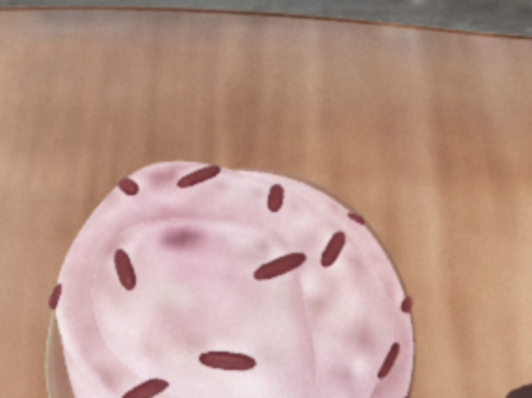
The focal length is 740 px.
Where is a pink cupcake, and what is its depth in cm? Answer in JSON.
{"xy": [248, 298], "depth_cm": 7.3}
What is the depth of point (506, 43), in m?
0.134
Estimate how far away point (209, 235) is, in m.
0.076
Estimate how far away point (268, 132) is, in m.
0.131
